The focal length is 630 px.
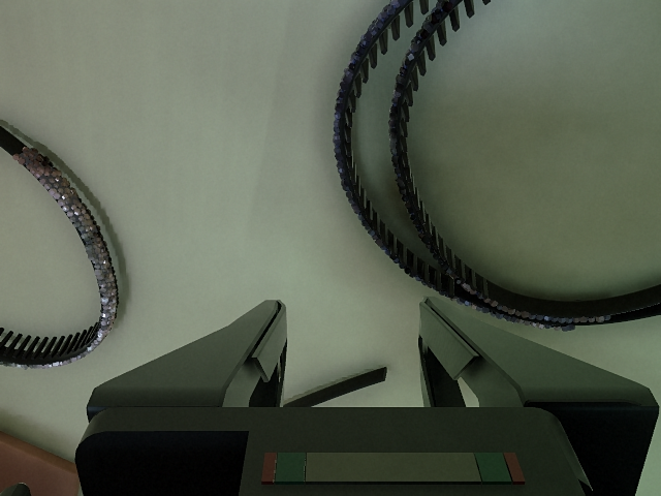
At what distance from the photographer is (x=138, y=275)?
0.283m

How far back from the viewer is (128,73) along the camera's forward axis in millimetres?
226

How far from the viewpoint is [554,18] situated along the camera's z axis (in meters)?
0.182

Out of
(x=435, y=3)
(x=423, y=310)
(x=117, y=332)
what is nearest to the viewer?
(x=423, y=310)

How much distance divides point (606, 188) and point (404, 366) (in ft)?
0.375

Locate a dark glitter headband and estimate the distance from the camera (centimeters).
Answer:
(637, 302), 21.7 centimeters

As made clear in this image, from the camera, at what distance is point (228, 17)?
0.673ft

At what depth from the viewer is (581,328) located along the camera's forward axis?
0.241m

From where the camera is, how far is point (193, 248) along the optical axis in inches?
10.45

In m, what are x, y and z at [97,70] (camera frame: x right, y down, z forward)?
(-0.084, -0.064, 0.228)

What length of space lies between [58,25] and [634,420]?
0.217 m

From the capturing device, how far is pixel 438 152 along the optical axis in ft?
0.702

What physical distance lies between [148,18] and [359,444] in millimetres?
176

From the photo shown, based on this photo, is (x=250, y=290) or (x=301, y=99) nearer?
(x=301, y=99)

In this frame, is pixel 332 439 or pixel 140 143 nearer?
pixel 332 439

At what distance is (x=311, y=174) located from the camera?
231 millimetres

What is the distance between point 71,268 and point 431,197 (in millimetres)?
171

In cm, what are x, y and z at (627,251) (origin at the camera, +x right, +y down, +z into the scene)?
(10.3, 0.1, 21.8)
